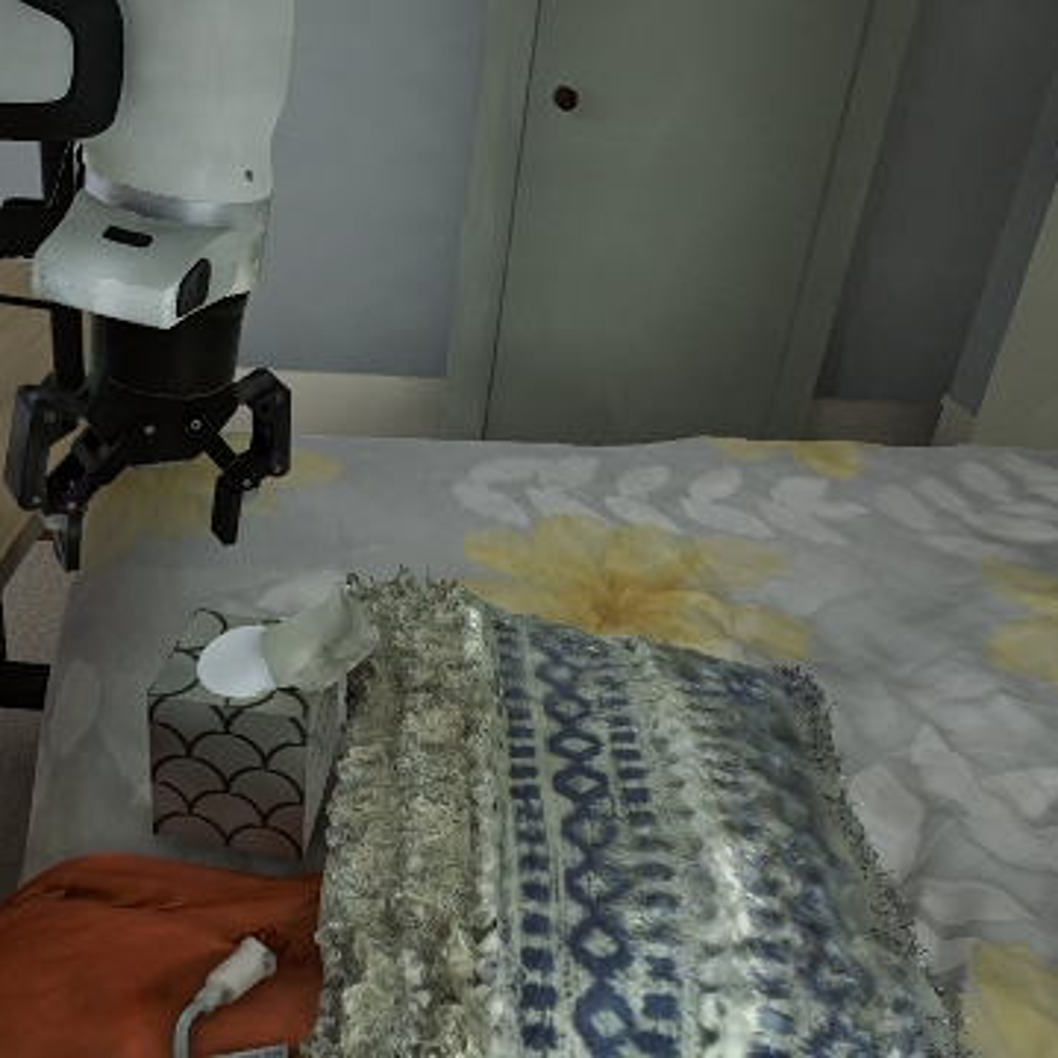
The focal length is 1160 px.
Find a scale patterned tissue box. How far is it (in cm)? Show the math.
Location: (213, 727)
Endpoints: (220, 845), (258, 617)
Size in the image = √((258 - 220)² + (845 - 617)²) = 231 px
Real size ≈ 16.9 cm
Distance = focal length · real size / size in the image = 1160 · 16.9 / 231 = 84.9 cm
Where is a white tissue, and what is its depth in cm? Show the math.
Location: (286, 645)
Endpoints: (270, 674), (364, 614)
Size in the image = √((364 - 270)² + (674 - 614)²) = 112 px
Real size ≈ 8.1 cm
Distance = focal length · real size / size in the image = 1160 · 8.1 / 112 = 83.9 cm
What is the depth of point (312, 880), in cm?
82.7
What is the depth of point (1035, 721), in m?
1.11
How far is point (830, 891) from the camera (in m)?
0.73
